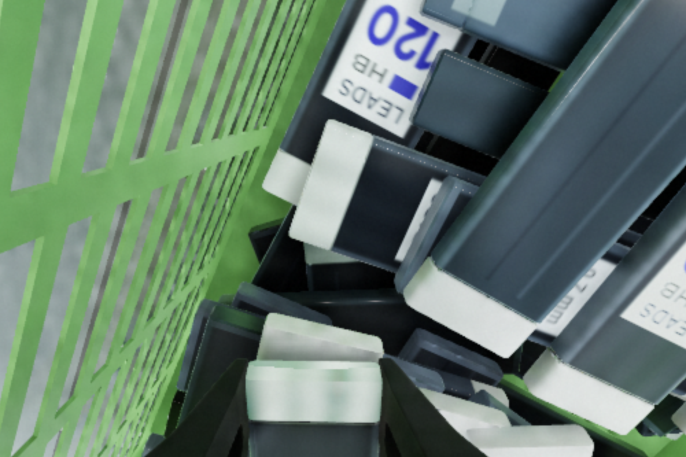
Sideways move to line up with the grey lead tube @ (x=678, y=54), please. Tell me briefly.
70 millimetres to the right, more or less.

The grey refill case @ (x=458, y=190), relative to the gripper: left side or right side? Answer in a sentence.
I'm going with right.

Tell me the along-axis distance from the gripper's tips to the grey lead tube @ (x=678, y=54). Tell me briefly.
13 millimetres in the pointing direction.

